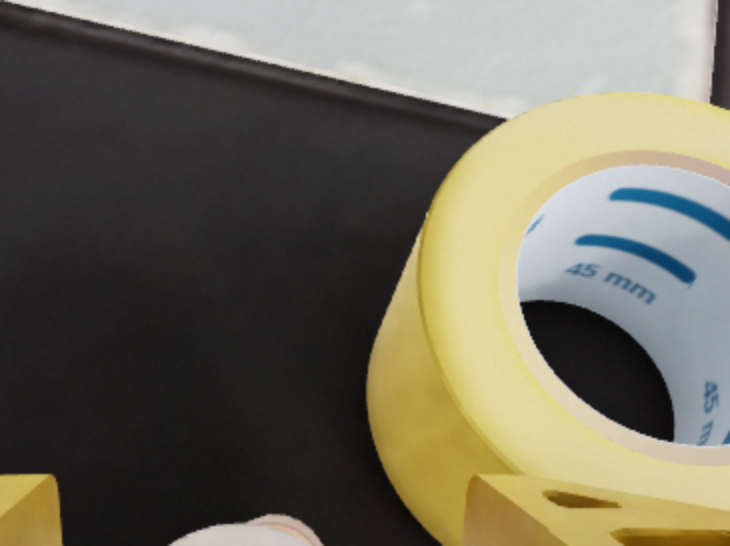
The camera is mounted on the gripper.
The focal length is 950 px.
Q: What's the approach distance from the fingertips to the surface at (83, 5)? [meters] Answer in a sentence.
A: The axial distance from the jaws to the surface at (83, 5) is 0.130 metres.
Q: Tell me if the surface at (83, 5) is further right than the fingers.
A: No
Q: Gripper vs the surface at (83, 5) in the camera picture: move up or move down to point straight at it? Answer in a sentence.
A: For the jaws to point directly at the surface at (83, 5), the camera frame direction is up.
